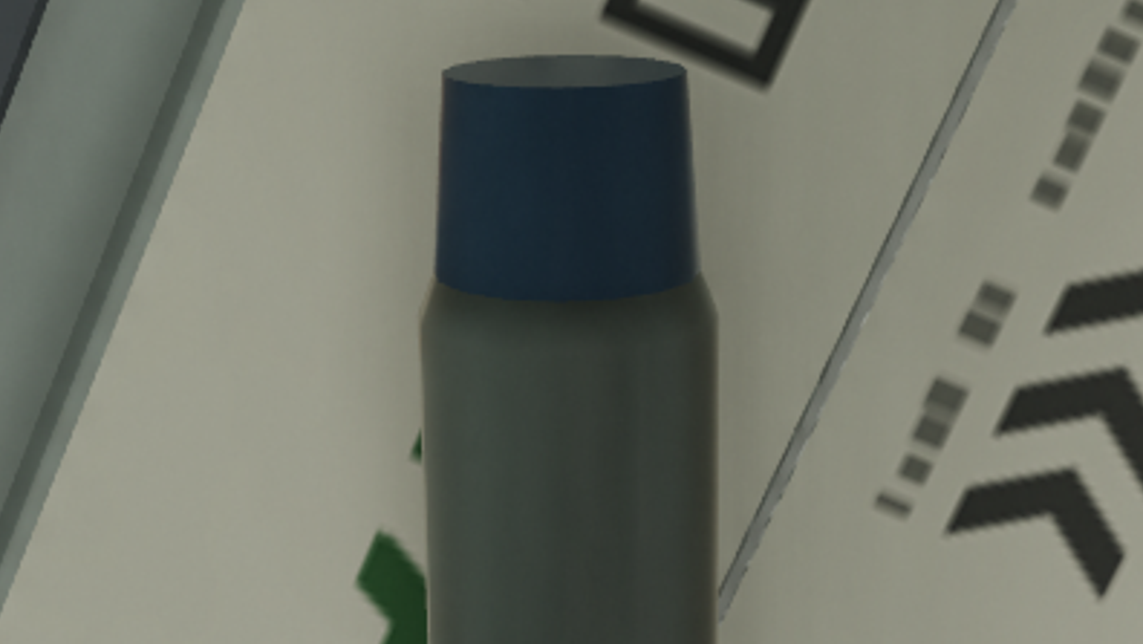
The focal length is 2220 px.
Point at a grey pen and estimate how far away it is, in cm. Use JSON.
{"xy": [596, 607], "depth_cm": 9.6}
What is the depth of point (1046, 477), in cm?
12.7
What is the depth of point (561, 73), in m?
0.10
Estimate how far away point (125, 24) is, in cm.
14.9
